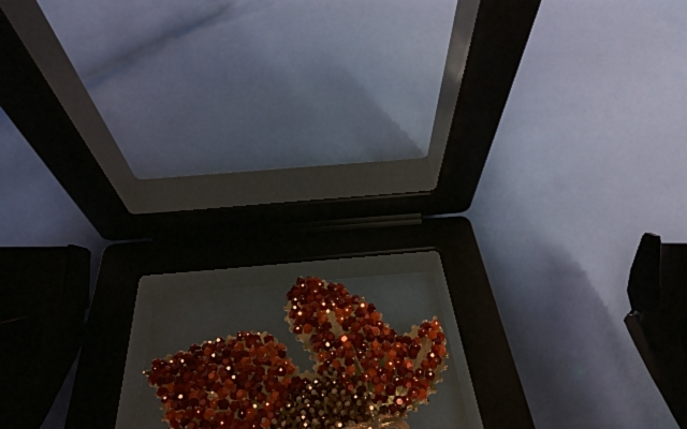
Q1. Is the red orange brooch seen at column 347, row 346 or the spot at pixel column 508, row 161 the nearer one?
A1. red orange brooch seen at column 347, row 346

Q2. Which has the lower depth value, the spot at pixel column 118, row 203 or the spot at pixel column 26, row 174?
A2. spot at pixel column 118, row 203

Q3. how about the spot at pixel column 30, row 306, is it farther than 4 cm from the camera
Write 1 for yes and 0 for no.
A3. 1

Q4. What's the straight distance from the spot at pixel column 30, row 306 over to the red orange brooch seen at column 347, row 346 in centimeters? Digits only.
A4. 4.5

Q5. What's the distance to the spot at pixel column 223, row 372 from the camera position in centimeters? Digits only.
A5. 7.2

